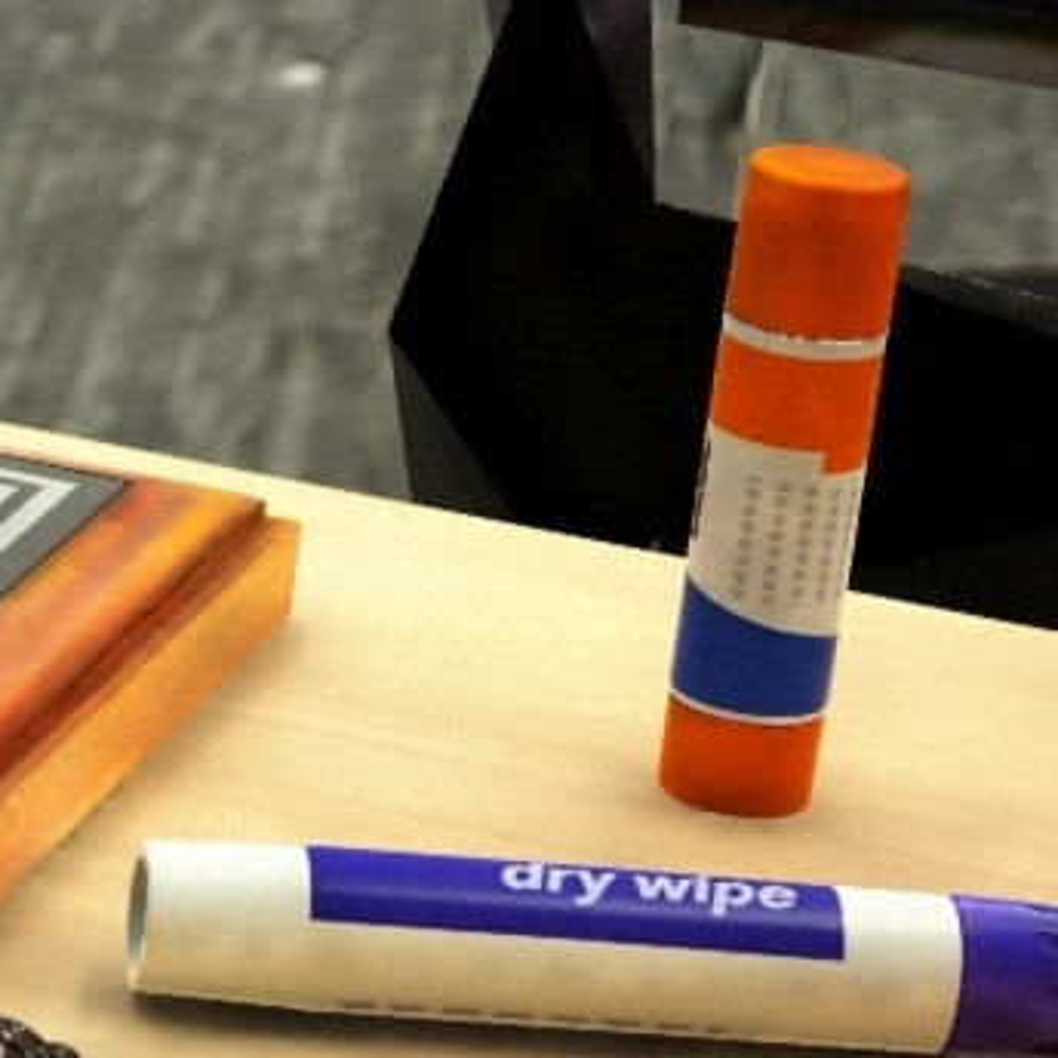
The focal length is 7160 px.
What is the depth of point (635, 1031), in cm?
79.8
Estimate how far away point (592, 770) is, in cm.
88.5
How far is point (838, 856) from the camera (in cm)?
86.6
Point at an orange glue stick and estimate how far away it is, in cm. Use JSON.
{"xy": [715, 739], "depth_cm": 87.2}
